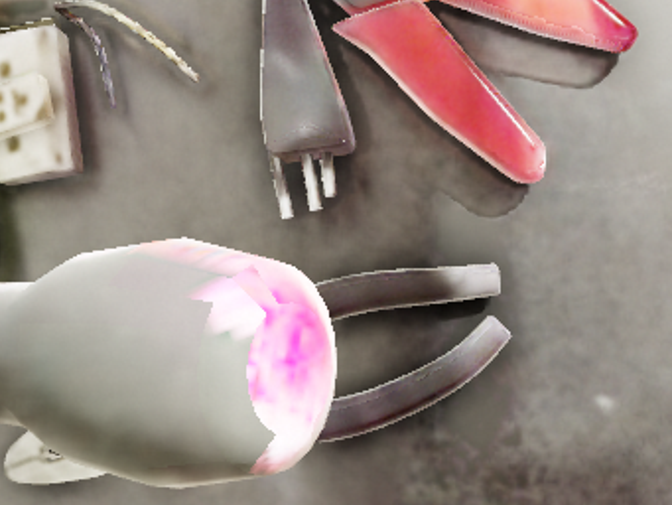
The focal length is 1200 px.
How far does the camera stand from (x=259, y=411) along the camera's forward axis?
139mm

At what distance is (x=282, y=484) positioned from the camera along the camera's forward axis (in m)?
0.395

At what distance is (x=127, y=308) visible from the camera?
5.60 inches

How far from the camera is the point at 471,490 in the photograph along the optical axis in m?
0.390

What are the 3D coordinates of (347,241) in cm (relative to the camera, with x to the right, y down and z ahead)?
(0.4, -0.3, 39.9)

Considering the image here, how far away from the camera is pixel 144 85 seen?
1.342 feet

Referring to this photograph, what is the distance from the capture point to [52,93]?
1.302ft

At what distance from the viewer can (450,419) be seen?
39.2cm

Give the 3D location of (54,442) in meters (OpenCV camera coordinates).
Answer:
(-0.036, 0.024, 0.154)

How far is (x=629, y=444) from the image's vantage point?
387 millimetres

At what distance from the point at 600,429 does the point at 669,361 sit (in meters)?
0.031
